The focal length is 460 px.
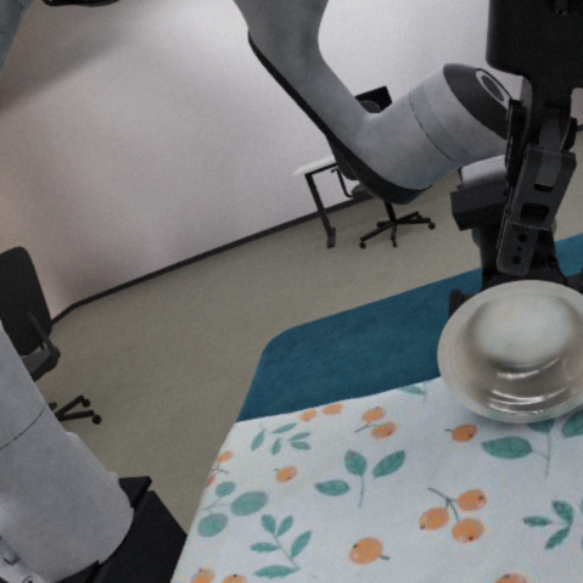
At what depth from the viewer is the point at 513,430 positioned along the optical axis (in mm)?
332

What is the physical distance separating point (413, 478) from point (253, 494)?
14.4 cm

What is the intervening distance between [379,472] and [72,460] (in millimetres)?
275

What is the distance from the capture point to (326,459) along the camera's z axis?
0.40 m

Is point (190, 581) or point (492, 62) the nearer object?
point (492, 62)

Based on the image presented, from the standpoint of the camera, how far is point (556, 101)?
0.19 meters

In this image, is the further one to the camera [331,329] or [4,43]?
[331,329]

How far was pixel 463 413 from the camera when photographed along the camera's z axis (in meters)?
0.38

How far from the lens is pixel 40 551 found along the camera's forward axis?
322mm

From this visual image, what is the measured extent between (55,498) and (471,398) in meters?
0.36

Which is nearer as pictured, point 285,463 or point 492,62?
point 492,62

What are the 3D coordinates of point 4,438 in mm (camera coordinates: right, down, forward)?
(-238, 124, 316)

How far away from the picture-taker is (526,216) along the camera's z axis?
0.749 feet

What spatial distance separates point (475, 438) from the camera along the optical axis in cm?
34.4

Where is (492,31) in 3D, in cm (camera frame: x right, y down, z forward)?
(10.9, -14.0, 20.3)

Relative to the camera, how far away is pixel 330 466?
38.5 cm

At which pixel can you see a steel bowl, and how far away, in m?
(519, 358), 0.352 m

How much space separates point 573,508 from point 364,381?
0.28 metres
